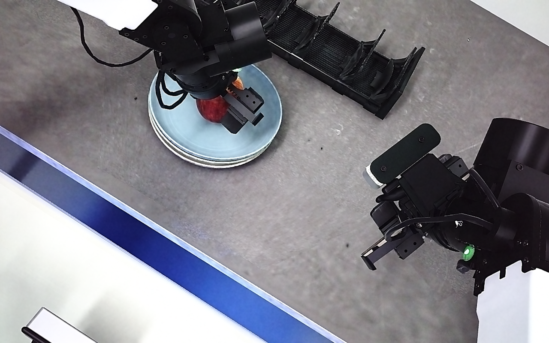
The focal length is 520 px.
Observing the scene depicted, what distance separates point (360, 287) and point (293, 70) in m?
0.380

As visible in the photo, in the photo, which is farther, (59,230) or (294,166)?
(294,166)

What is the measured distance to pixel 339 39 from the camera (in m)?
0.940

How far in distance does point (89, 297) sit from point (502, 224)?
1.653 ft

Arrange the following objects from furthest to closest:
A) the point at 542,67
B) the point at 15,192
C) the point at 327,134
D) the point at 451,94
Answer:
the point at 542,67, the point at 451,94, the point at 327,134, the point at 15,192

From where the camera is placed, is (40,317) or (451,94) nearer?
(40,317)

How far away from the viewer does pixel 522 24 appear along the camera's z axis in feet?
3.549

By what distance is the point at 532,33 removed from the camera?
1086mm

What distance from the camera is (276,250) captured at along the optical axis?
2.432ft

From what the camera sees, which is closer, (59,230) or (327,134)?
(59,230)

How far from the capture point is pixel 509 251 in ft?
1.111

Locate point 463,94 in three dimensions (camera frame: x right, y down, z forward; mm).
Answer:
(349, -142, 965)

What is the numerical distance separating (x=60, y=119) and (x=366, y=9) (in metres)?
0.594

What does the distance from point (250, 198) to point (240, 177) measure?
3.6 cm

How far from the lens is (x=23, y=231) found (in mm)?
668

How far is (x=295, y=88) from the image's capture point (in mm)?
880

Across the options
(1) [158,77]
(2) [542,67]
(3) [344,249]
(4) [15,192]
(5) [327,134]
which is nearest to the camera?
(1) [158,77]

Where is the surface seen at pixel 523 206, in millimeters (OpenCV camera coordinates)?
(164, 23, 345)

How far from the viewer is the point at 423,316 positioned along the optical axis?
0.748 m

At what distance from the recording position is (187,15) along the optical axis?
493 millimetres

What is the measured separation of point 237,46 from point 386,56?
0.488 m

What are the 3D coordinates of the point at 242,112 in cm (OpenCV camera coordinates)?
(-3.9, -7.4, 65.5)

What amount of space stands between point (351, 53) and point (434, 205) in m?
0.535
